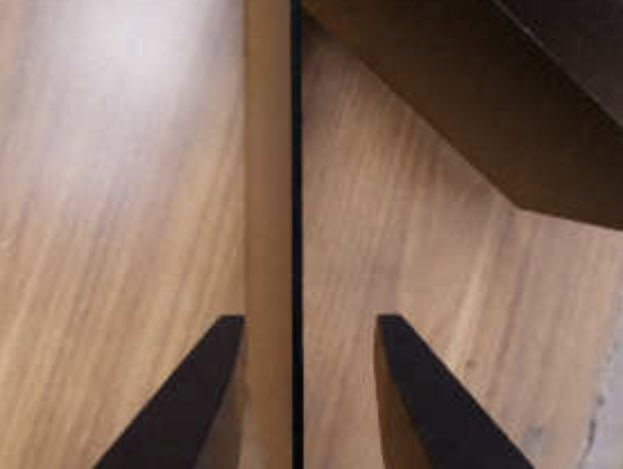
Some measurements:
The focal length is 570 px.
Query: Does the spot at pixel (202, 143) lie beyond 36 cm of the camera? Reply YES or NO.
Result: NO
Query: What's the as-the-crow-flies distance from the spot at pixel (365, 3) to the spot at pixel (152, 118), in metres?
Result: That's roughly 0.101 m.
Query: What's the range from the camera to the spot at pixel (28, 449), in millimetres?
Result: Roughly 238 mm.
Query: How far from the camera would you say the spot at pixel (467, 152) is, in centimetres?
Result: I'd estimate 22.7 cm.
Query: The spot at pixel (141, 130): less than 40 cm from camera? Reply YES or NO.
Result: YES
